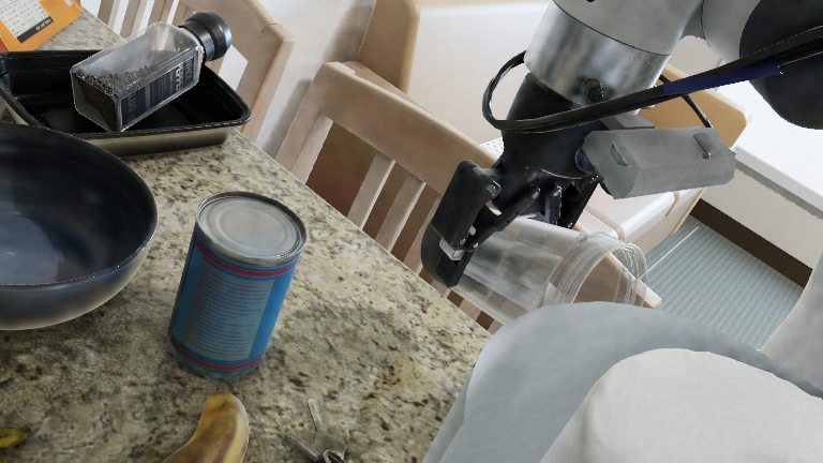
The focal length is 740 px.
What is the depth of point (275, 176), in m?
0.767
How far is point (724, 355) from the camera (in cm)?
26.0
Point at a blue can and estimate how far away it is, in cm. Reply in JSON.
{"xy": [253, 268], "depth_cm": 47.1}
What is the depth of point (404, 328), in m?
0.646
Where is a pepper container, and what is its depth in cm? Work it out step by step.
Position in the image: (120, 81)
Endpoints: (76, 109), (201, 44)
Apparent span = √((201 - 76)² + (109 - 44)²) = 141 px
Physical span ≈ 13.7 cm
Depth = focal length × physical span / apparent span = 740 × 13.7 / 141 = 71.9 cm
